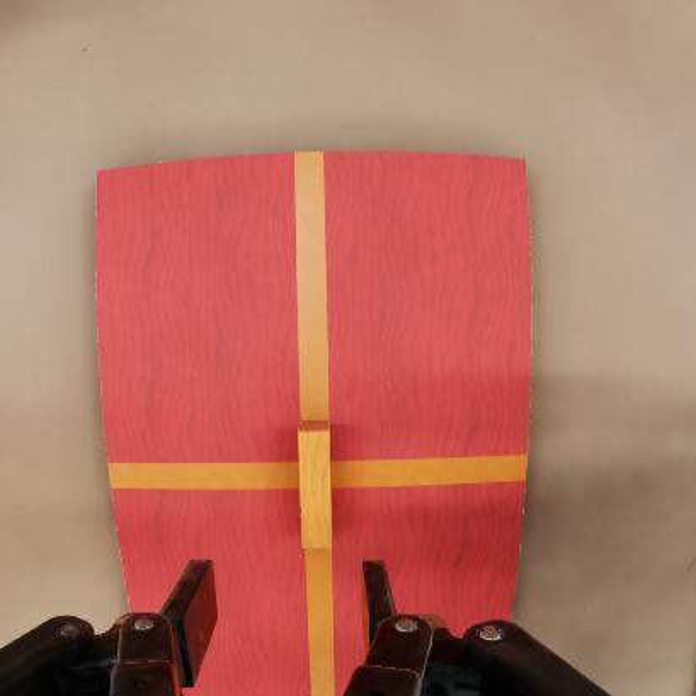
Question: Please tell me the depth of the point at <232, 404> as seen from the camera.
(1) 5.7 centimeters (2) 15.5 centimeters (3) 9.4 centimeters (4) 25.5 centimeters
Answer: 4

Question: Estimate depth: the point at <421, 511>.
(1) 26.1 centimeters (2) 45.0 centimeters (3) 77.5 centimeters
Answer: 1

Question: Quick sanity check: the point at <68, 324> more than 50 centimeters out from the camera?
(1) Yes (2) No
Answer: 2

